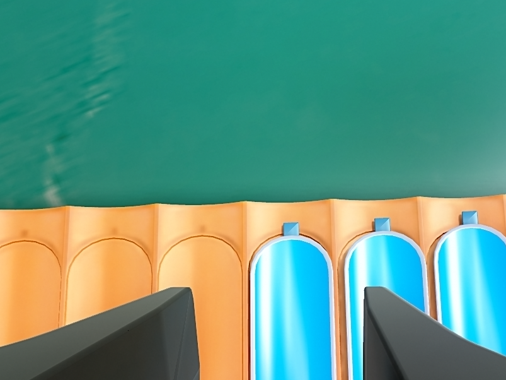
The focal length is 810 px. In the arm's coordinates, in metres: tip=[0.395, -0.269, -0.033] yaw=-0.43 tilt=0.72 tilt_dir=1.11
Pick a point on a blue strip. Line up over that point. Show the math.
Blue strip: pixel (289, 333)
Where the gripper would land: (290, 365)
Offset right in the picture ≈ 0.000 m
Offset up in the picture ≈ 0.005 m
Picture right, in the arm's axes = (cos(yaw), sin(yaw)) = (cos(-0.43), sin(-0.43)) = (0.909, -0.417)
Picture up, in the arm's axes = (-sin(yaw), cos(yaw)) = (0.417, 0.909)
Move = offset right × picture right + offset up × picture up = 0.000 × (0.909, -0.417) + 0.005 × (0.417, 0.909) = (0.002, 0.005) m
Target = tip + move = (0.395, -0.269) + (0.002, 0.005) = (0.397, -0.264) m
Length of the move = √(0.002² + 0.005²) = 0.005 m
Already lined up (within 0.02 m)? 0.005 < 0.02, so yes
